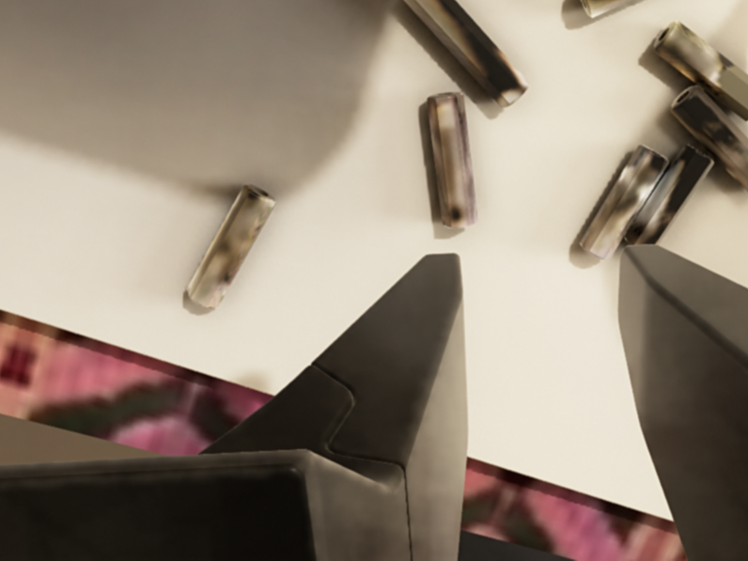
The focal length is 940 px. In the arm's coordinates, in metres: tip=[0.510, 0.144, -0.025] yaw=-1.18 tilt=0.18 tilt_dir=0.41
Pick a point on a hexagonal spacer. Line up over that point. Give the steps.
Hexagonal spacer: pixel (453, 106)
Spot straight below the gripper: (505, 186)
Error right in the image ≈ -0.009 m
Error up in the image ≈ 0.016 m
Image right, in the arm's axes = (cos(yaw), sin(yaw)) = (cos(-1.18), sin(-1.18)) = (0.381, -0.925)
Image up, in the arm's axes = (-sin(yaw), cos(yaw)) = (0.925, 0.381)
Move = error right * image right + error up * image up = -0.009 * (0.381, -0.925) + 0.016 * (0.925, 0.381) = (0.011, 0.014) m
Goal = tip + move = (0.510, 0.144) + (0.011, 0.014) = (0.521, 0.158) m
Length of the move = sqrt(0.011^2 + 0.014^2) = 0.018 m
Lined up before the move (within 0.02 m)? 0.018 < 0.02, so yes
